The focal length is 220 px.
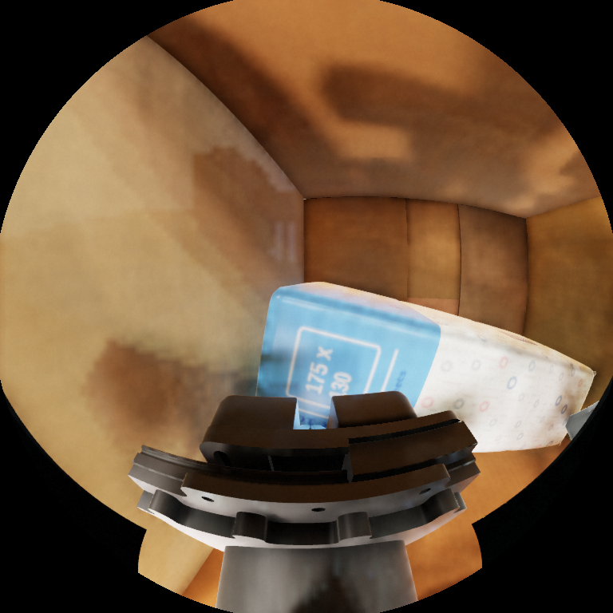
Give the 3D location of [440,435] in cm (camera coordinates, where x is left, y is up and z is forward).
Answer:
(-2.9, -2.8, 3.5)

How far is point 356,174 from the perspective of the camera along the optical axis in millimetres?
178

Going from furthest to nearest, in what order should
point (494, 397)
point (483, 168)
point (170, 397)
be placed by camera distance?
point (483, 168) → point (494, 397) → point (170, 397)

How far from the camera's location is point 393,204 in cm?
22.8

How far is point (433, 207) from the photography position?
0.220m

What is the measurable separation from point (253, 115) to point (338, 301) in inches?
4.80

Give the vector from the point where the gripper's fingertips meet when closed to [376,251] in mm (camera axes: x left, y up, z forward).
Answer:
(-80, 154, 97)

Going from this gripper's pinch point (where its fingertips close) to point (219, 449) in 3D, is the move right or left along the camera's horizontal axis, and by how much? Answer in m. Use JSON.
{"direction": "left", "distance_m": 0.020}

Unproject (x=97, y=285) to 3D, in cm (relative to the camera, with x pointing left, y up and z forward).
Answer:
(5.7, 0.6, 3.9)

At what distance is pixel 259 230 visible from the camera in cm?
13.9

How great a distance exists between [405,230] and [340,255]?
0.282ft

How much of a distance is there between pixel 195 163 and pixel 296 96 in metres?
0.065

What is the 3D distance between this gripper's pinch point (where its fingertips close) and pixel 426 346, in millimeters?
102

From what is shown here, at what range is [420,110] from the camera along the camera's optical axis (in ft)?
0.245

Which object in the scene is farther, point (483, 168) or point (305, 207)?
point (305, 207)

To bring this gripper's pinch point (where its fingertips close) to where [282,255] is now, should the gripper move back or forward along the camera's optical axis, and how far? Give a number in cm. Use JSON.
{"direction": "forward", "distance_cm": 4.3}

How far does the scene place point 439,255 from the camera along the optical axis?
0.228 metres

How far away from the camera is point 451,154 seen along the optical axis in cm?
11.1

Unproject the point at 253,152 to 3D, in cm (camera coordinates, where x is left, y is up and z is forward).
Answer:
(3.6, 10.3, 11.8)

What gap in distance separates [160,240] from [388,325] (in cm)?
10.6

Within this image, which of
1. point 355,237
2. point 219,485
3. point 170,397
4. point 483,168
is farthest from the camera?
point 355,237

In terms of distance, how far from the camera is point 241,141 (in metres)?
0.101

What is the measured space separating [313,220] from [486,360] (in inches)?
9.15

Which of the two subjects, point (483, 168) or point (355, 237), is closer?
point (483, 168)

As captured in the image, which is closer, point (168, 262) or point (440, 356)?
point (168, 262)

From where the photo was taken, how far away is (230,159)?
9.5cm

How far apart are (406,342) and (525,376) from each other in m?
0.097
